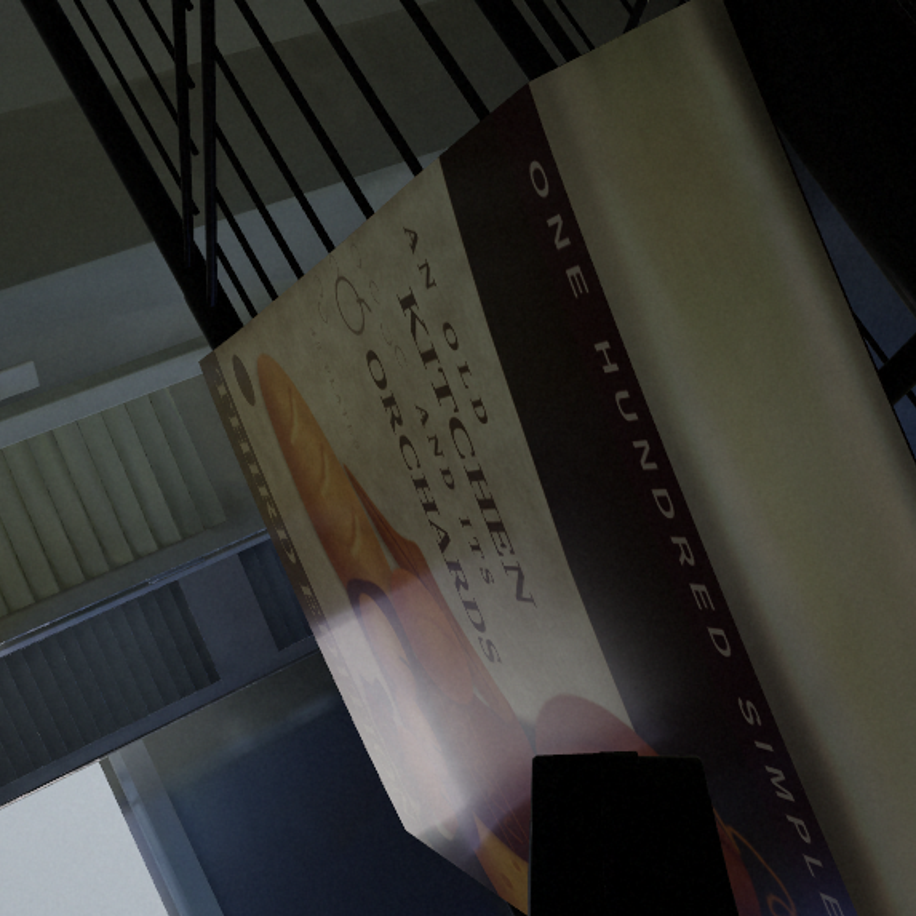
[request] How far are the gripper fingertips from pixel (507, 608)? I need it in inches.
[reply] ~3.6 in
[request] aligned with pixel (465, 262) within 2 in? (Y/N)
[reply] Y
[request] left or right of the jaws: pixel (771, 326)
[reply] Right
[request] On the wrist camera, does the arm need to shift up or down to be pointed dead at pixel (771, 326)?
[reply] Up
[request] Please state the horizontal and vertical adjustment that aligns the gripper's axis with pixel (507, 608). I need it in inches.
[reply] 0.3 in to the left / 1.1 in down
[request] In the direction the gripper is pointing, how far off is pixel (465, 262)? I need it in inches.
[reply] ~2.8 in
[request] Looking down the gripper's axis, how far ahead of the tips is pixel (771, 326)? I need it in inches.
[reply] ~2.0 in
